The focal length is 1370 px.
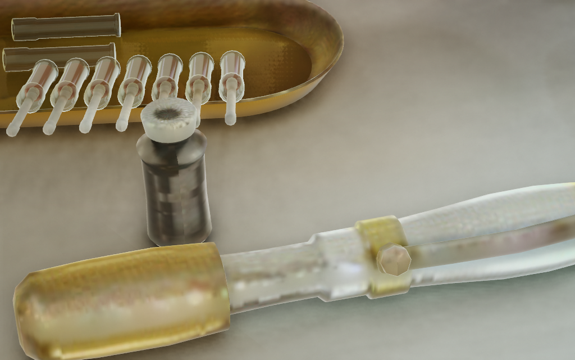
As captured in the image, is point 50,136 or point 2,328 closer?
point 2,328

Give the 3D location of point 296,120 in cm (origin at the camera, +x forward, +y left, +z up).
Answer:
(50.5, -0.3, 2.2)

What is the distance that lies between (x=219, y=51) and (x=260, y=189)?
3.75 inches

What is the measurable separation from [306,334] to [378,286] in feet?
0.09

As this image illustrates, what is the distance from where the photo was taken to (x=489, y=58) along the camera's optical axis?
1.765 ft

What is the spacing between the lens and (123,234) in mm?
451

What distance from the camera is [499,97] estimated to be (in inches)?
20.24

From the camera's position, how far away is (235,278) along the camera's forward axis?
1.302ft

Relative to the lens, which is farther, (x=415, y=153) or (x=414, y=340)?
(x=415, y=153)

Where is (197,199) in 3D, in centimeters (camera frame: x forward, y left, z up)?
(43.5, 2.9, -0.6)

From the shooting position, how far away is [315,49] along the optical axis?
1.781 feet

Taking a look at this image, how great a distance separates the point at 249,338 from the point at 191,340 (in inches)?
0.67

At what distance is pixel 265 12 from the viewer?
56.2 centimetres

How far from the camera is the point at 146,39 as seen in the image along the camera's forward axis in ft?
1.82

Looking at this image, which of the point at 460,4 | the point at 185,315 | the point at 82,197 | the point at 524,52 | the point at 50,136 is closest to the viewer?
the point at 185,315

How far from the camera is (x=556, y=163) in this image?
0.48 meters

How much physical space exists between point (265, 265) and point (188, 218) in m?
0.05
